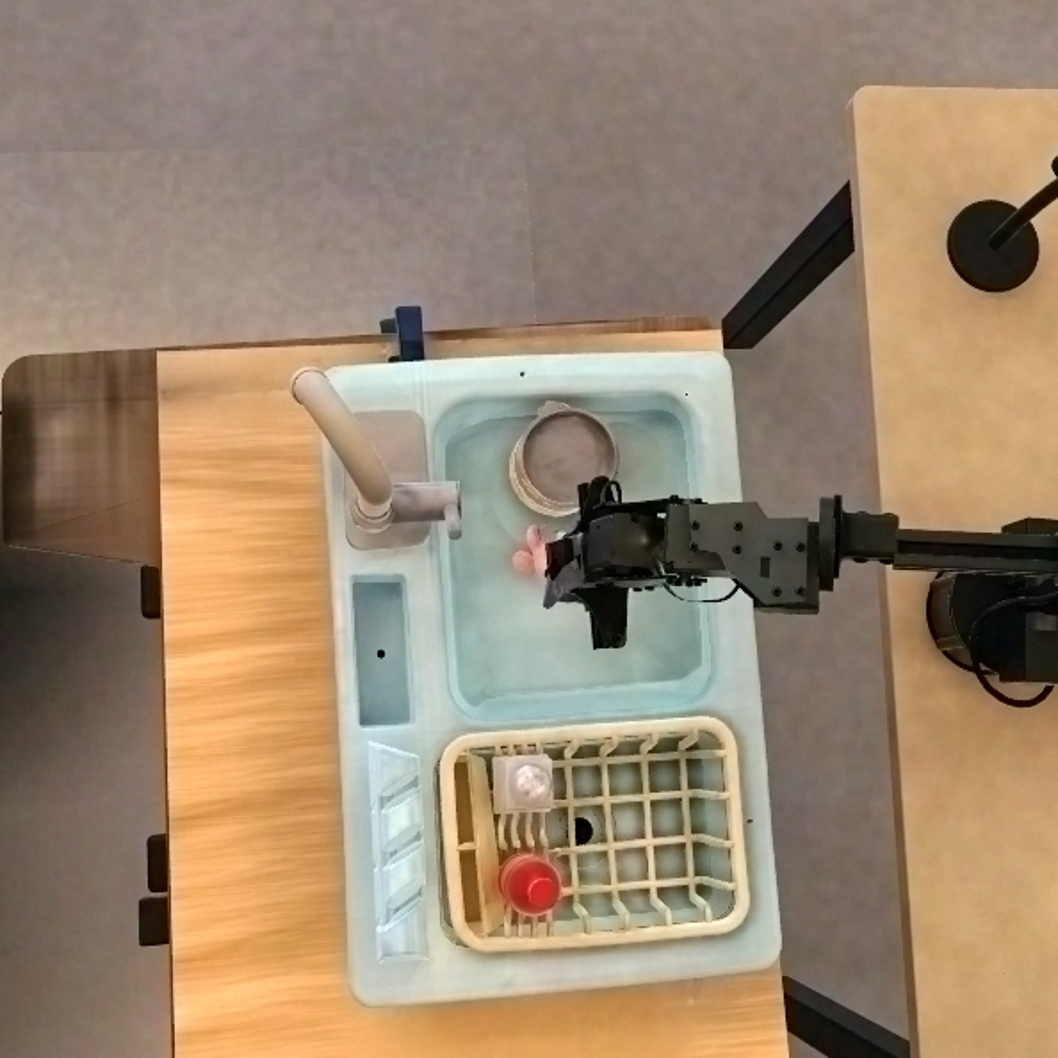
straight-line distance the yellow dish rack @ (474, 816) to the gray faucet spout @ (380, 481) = 24.3cm.
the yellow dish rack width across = 13.2cm.
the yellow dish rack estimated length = 18.6cm.
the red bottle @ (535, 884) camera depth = 98.4cm.
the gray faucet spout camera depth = 94.3cm.
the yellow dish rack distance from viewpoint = 105.6cm.
